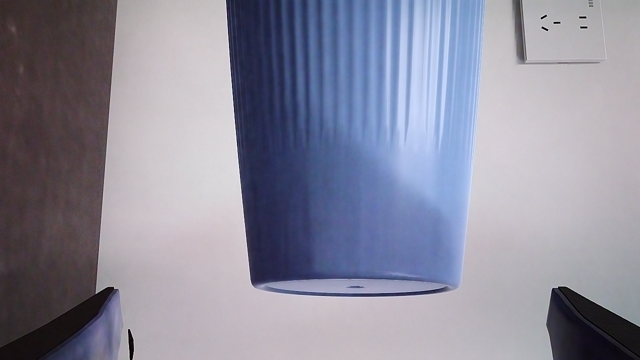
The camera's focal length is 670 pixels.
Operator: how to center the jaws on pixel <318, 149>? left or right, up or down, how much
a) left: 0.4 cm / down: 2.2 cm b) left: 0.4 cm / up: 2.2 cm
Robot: b
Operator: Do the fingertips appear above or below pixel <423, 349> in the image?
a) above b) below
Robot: a
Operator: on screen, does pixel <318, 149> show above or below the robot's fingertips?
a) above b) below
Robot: a
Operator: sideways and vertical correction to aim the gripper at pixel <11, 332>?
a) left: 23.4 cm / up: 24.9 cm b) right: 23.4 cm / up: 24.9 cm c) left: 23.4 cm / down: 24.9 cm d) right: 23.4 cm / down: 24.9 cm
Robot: c
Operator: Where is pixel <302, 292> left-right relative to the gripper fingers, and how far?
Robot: Left: 0.9 cm
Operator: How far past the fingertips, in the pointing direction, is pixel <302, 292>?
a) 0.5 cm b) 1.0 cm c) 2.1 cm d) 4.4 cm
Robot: d
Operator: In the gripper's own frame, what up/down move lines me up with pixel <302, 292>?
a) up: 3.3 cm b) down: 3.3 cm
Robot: b
